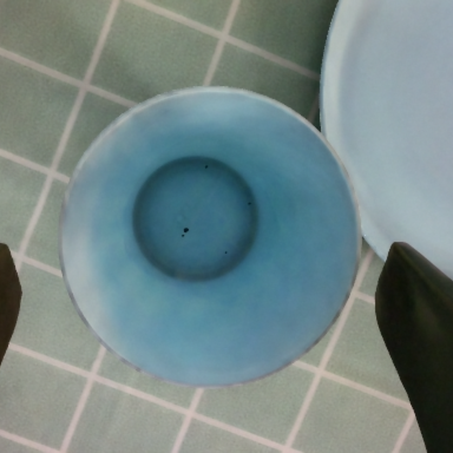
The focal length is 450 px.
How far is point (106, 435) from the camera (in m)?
0.201
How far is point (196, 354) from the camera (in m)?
0.130
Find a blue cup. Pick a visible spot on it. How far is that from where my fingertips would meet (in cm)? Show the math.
Where the fingertips would meet: at (196, 263), depth ~ 12.6 cm
Blue cup: at (247, 249), depth ~ 19.0 cm
Forward = object depth - fingertip depth = 19.0 - 12.6 = 6.4 cm
Right of the fingertips ~ 2.3 cm
Down from the fingertips ~ -0.1 cm
Total distance = sqrt(forward**2 + right**2 + down**2) = sqrt(6.4**2 + 2.3**2 + (-0.1)**2) = 6.8 cm
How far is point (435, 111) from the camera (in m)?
0.187
